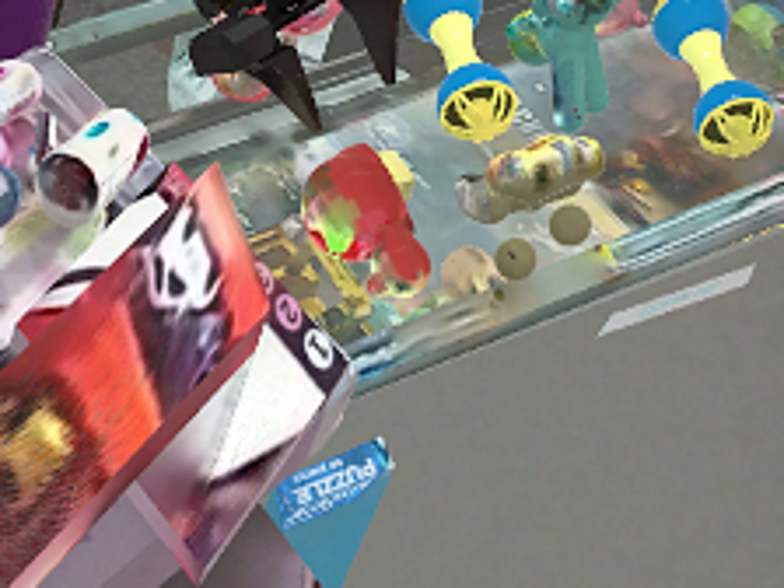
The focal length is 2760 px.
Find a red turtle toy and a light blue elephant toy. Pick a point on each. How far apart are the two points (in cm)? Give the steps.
Red turtle toy: at (348, 187), depth ≈ 201.5 cm
Light blue elephant toy: at (582, 89), depth ≈ 220.6 cm
Offset across the image ≈ 22.3 cm
Depth offset = 220.6 − 201.5 = 19.1 cm
Distance = √(offset across the image² + depth offset²) = √(22.3² + 19.1²) = 29.4 cm
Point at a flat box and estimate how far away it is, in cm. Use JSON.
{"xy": [215, 477], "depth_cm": 178.5}
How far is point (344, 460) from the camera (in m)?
2.003
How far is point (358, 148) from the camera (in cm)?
204.4
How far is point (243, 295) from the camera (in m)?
1.824
